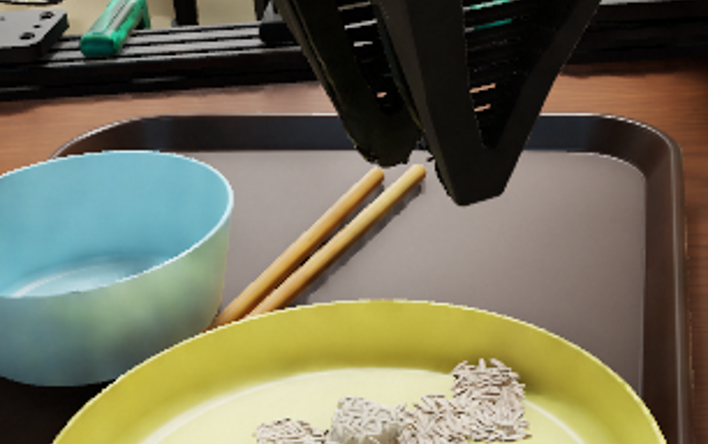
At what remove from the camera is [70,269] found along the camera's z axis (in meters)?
0.502

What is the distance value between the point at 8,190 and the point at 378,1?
28.3cm

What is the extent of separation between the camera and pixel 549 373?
38.9cm

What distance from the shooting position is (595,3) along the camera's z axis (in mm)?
264

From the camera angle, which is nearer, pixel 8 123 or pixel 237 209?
pixel 237 209

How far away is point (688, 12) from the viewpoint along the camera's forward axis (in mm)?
662

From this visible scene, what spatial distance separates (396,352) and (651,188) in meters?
0.166

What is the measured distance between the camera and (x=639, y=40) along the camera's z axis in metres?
0.680

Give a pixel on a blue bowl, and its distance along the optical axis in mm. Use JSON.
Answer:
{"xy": [75, 311], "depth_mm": 397}

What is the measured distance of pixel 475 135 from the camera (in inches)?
10.57

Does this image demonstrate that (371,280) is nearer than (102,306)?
No

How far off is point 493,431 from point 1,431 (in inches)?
6.72

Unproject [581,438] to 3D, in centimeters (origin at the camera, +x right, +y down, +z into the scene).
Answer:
(7.1, 6.8, 37.0)

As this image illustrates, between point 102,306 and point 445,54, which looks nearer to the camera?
point 445,54

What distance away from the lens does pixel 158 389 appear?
0.398m

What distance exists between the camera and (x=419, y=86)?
0.256 m

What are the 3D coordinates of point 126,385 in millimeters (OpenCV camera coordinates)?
(-75, 54, 389)

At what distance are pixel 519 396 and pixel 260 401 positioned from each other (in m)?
0.088
